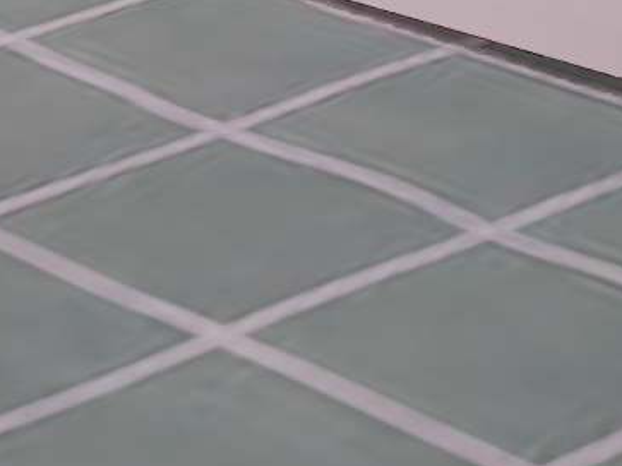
(1) How far into the scene is pixel 521,257, counting from the camera, in mm?
Solution: 337
(2) How far into the scene is pixel 131,149, counting from the camera, in mm?
Solution: 374
(3) How far into the scene is pixel 163,36, counting from the camera, in mm?
Solution: 411
